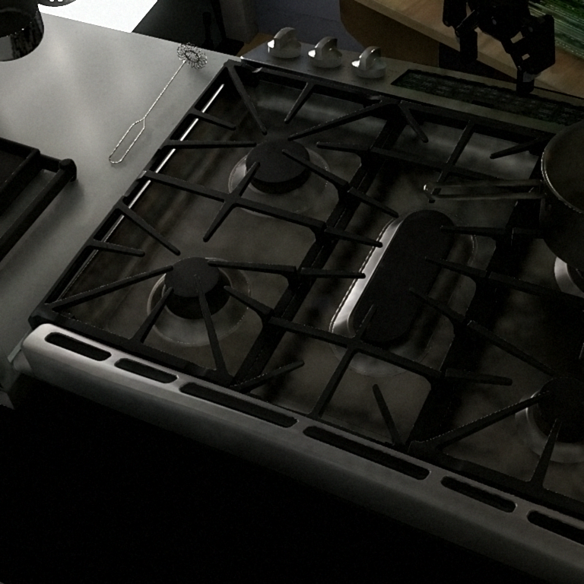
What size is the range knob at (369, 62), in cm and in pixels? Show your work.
True span ~ 4.9 cm
Endpoints: (352, 62), (385, 62)
Apparent span = 385 - 352 = 33 px
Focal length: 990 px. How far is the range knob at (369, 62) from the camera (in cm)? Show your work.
Distance = focal length * true span / apparent span = 990 * 4.9 / 33 = 147.0 cm
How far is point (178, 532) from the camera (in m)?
1.355
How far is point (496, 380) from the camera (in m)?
1.074
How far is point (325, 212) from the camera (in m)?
1.356
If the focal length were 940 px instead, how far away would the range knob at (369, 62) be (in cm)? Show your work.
Distance = focal length * true span / apparent span = 940 * 4.9 / 33 = 139.6 cm
